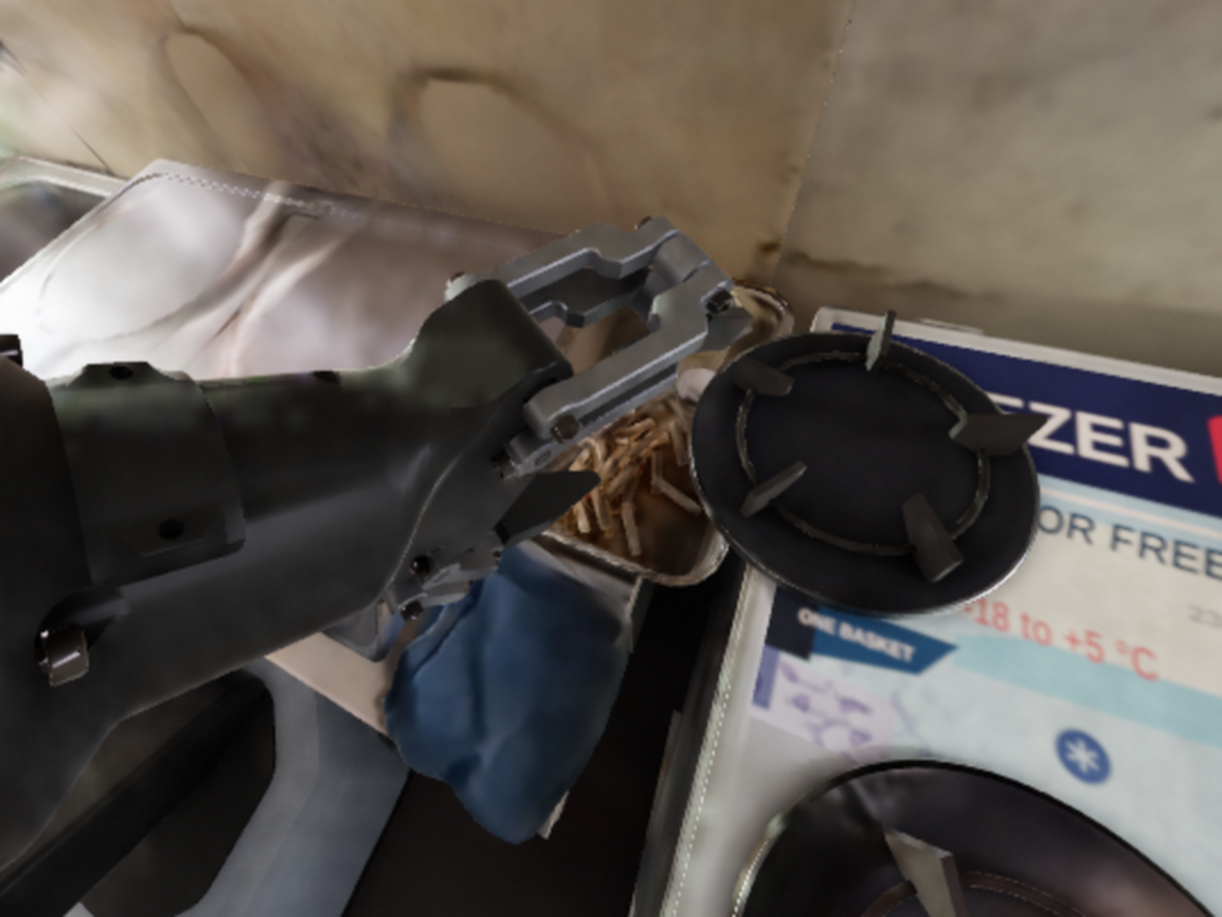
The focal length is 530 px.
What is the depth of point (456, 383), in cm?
9.6
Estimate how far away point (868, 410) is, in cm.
37.7
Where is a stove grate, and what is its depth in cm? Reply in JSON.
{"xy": [981, 428], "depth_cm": 31.4}
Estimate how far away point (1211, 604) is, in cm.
28.6
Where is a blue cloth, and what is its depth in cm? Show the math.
Location: (547, 649)
Endpoints: (432, 627), (594, 746)
Apparent size = √((594 - 432)² + (746 - 627)²) = 201 px
True size ≈ 14.2 cm
Distance from the camera = focal length × true size / apparent size = 530 × 14.2 / 201 = 37.4 cm
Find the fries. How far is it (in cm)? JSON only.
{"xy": [629, 456], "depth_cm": 44.7}
